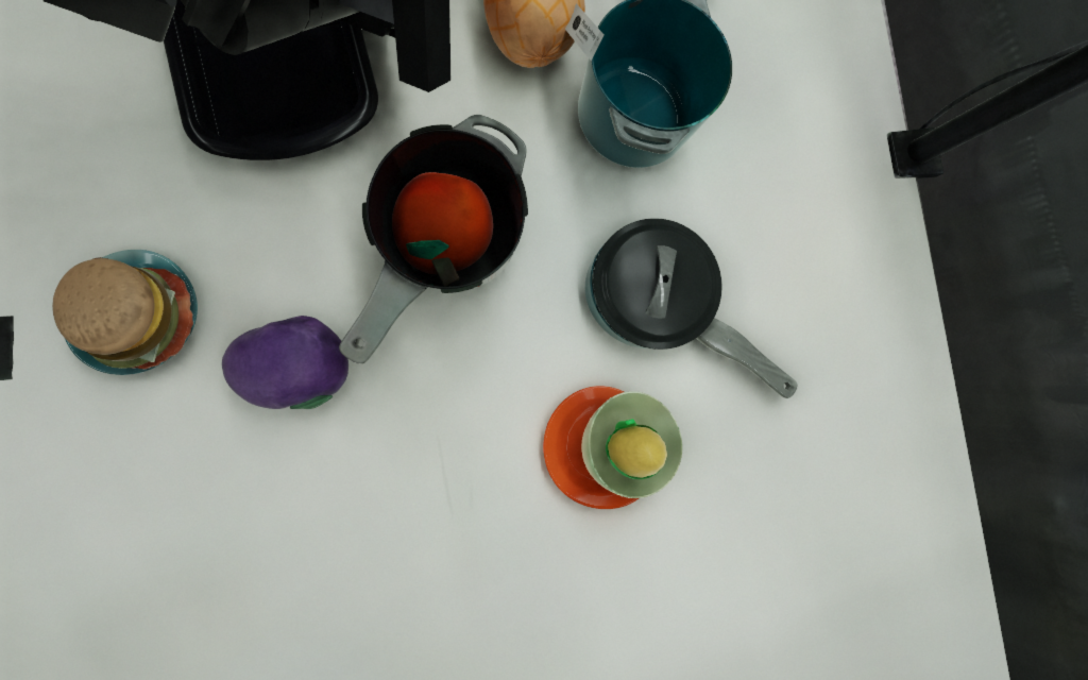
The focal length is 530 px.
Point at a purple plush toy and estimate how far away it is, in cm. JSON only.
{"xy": [293, 377], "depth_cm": 37.6}
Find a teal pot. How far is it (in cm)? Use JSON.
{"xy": [663, 85], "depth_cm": 49.7}
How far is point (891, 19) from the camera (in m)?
1.025
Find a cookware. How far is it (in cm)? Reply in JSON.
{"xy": [659, 287], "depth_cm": 43.0}
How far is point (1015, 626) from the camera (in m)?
1.027
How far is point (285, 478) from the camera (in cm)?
42.4
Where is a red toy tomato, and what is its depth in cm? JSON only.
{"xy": [442, 238], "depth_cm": 38.5}
